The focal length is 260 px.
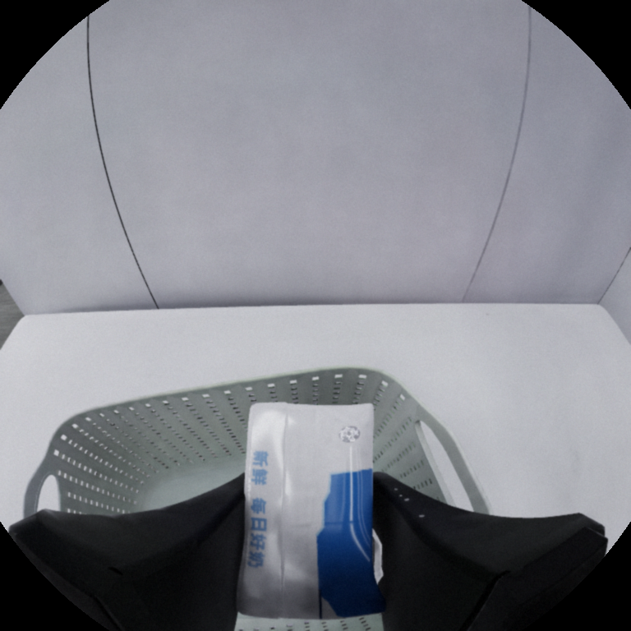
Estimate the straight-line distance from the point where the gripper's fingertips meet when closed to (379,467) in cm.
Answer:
9.6

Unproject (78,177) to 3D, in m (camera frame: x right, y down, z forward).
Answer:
(-0.256, -0.149, 0.168)

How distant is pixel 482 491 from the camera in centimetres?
6.6

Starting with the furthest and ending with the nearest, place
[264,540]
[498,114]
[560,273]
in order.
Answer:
1. [560,273]
2. [498,114]
3. [264,540]

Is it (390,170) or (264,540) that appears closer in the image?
(264,540)

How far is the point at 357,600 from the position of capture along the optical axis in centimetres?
3.3

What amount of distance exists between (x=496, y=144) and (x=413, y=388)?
24.0 cm

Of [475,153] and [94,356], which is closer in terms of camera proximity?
[475,153]

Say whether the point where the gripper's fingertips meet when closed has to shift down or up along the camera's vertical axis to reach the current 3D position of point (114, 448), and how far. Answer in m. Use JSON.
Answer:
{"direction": "down", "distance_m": 0.025}

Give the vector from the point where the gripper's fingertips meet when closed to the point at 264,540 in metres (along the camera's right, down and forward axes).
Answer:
(-0.012, -0.006, -0.027)

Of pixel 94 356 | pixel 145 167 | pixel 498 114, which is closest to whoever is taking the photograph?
pixel 498 114

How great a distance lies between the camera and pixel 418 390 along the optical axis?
212mm

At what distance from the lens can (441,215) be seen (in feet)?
0.71

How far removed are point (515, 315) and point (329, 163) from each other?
0.30 meters

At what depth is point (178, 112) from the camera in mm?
147

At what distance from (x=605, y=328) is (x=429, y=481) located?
49.2 centimetres

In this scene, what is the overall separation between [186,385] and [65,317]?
0.30 meters

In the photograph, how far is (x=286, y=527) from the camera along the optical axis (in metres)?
0.05

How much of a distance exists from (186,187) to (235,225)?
0.201ft

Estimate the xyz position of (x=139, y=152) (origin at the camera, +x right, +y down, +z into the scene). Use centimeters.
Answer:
(-16.2, -15.0, 16.6)

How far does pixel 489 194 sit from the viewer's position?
195 millimetres

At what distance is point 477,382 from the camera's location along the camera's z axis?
213 mm

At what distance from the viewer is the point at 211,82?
0.13 metres

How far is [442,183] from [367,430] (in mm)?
222

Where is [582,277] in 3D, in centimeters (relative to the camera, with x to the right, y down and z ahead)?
(44.4, -6.4, 26.5)

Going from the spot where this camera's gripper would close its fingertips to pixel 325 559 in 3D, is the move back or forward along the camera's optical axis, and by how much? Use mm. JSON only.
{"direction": "back", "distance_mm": 31}

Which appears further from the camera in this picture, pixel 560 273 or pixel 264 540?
pixel 560 273
